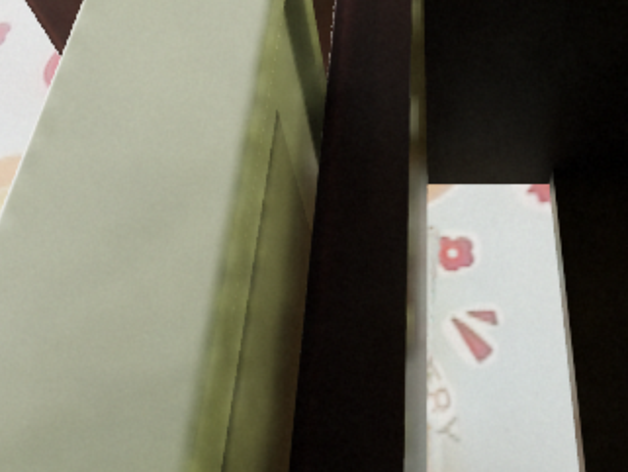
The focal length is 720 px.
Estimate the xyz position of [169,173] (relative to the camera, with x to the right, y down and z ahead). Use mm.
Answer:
(-12, -5, 64)

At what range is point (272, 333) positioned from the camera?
89mm

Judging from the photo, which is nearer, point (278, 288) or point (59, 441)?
point (59, 441)

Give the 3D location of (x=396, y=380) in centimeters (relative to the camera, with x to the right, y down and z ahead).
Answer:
(1.0, 1.7, 8.6)

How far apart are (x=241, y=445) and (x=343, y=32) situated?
0.07 m

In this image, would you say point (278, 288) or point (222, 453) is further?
point (278, 288)

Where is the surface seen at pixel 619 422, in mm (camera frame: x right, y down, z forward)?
(112, 69, 255)

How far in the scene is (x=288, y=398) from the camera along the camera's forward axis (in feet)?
0.32

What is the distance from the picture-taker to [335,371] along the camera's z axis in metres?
0.09

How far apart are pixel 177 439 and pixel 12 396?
1.3 centimetres

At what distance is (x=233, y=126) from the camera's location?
6.6 centimetres

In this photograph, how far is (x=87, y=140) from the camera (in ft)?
0.22

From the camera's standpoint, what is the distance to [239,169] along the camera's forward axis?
0.209ft

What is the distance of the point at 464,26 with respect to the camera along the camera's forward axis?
0.24m

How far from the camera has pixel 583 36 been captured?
0.24 meters

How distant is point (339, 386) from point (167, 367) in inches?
1.42

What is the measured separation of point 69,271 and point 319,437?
0.04m

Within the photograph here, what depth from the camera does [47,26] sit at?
10.55 inches

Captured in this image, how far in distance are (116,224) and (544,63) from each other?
22.7 centimetres

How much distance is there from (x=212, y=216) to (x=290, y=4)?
43 mm
